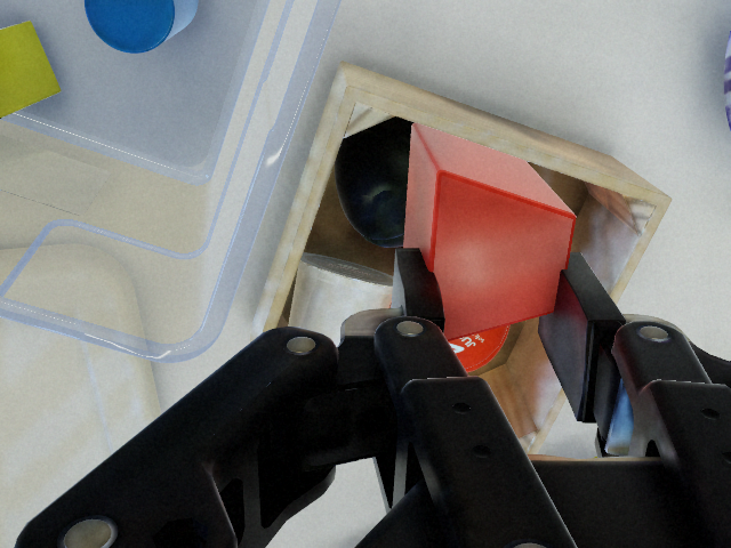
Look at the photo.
The red block at (515, 247) is how far from the camera (centimetres)? Leave out the unit. -> 15.6
Is pixel (83, 485) less than 4.1 cm away from where the picture was taken? -> no
Where along the depth axis is pixel (401, 94), counting from the camera (centimetres)? Leave out the unit. -> 28.8
camera to pixel (159, 42) distance pls
Give it in centimetres. Leave out the unit. -> 25.2
What's the depth to pixel (690, 63) (centimetres)? Leave out the unit. -> 32.9
